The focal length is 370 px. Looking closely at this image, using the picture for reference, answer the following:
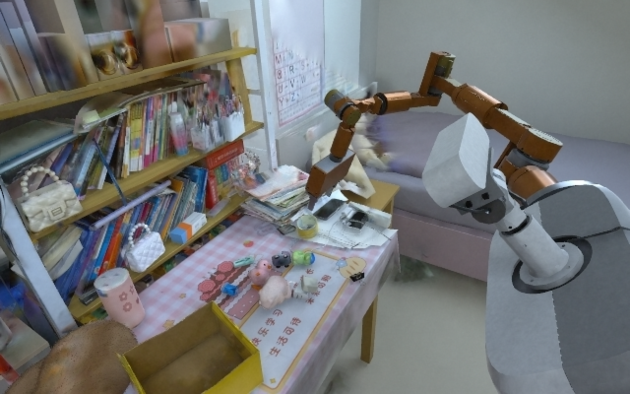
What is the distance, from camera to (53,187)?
0.89 meters

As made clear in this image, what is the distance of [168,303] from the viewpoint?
1.11m

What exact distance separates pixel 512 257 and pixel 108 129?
3.442ft

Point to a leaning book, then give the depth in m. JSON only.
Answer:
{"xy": [151, 149], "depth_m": 1.172}

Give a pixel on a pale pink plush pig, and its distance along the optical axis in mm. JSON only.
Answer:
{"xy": [275, 293], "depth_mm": 1051}

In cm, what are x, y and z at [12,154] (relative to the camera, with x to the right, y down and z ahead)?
(-66.8, -9.4, 81.9)

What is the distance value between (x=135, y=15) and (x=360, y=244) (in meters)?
0.98

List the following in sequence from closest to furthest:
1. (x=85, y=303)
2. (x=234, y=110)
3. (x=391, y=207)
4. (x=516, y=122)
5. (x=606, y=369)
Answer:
(x=606, y=369) < (x=516, y=122) < (x=85, y=303) < (x=234, y=110) < (x=391, y=207)

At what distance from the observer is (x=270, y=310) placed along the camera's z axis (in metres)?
1.07

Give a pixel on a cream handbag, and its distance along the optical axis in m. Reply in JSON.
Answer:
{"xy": [44, 211], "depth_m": 0.872}

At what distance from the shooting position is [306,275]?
1.20 meters

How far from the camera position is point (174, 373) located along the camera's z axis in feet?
2.97

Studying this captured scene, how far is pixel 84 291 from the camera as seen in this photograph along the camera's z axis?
1.08m

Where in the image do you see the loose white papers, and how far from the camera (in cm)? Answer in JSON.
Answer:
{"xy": [324, 227], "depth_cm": 139.9}

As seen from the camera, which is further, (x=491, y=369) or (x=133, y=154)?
(x=133, y=154)

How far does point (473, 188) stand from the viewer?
33.8 cm

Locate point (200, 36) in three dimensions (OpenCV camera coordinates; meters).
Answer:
(-0.372, -0.519, 1.205)

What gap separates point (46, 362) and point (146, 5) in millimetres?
934

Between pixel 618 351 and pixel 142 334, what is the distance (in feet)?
3.43

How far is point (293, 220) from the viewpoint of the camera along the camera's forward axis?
1.43m

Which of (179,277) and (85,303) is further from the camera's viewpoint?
(179,277)
